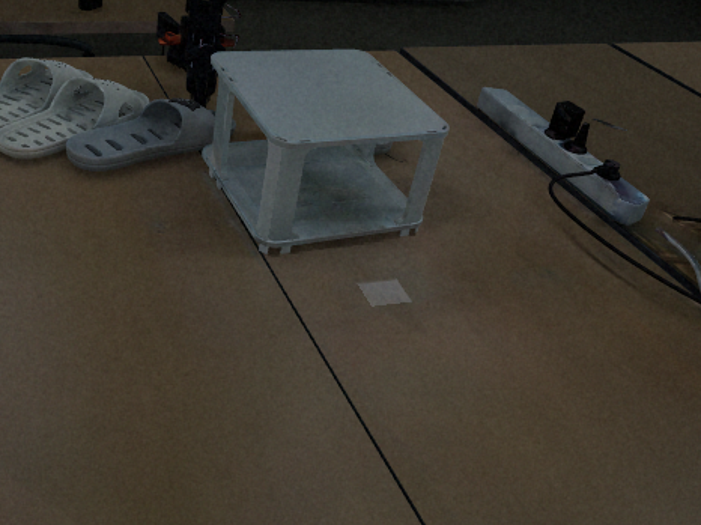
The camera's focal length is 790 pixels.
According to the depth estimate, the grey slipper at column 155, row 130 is 46.4 in from the camera.
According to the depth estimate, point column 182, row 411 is 30.0 in from the camera.
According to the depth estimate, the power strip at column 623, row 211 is 46.7 in from the camera.
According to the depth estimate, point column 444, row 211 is 45.6 in from the camera.
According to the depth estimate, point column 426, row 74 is 62.9 in from the camera.
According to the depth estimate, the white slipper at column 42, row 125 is 45.0 in from the camera.
